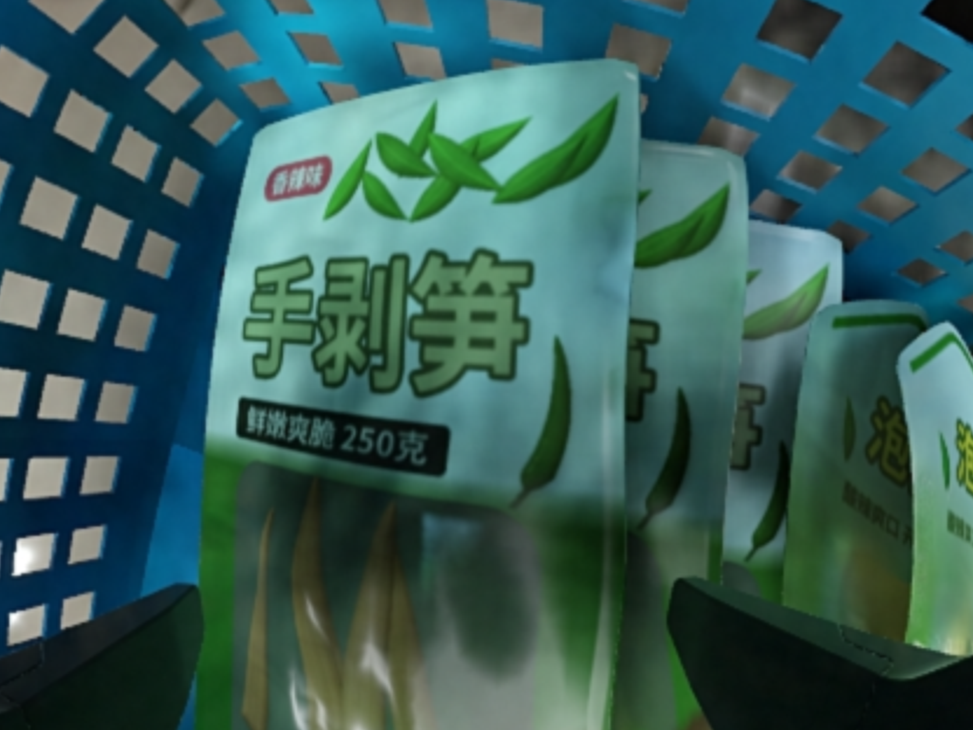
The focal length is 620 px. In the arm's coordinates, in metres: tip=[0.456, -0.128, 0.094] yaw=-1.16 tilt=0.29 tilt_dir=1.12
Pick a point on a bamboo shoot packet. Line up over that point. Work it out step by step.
Bamboo shoot packet: pixel (363, 232)
Spot straight below the gripper: (449, 598)
Offset right in the image ~ -0.021 m
Offset up in the image ~ 0.078 m
Image right, in the arm's axes = (cos(yaw), sin(yaw)) = (cos(-1.16), sin(-1.16)) = (0.399, -0.917)
Image up, in the arm's axes = (-sin(yaw), cos(yaw)) = (0.917, 0.399)
Move = offset right * image right + offset up * image up = -0.021 * (0.399, -0.917) + 0.078 * (0.917, 0.399) = (0.063, 0.050) m
Goal = tip + move = (0.456, -0.128) + (0.063, 0.050) = (0.519, -0.078) m
Distance to move = sqrt(0.063**2 + 0.050**2) = 0.080 m
Lined up already (within 0.02 m)? 0.080 >= 0.02, so no
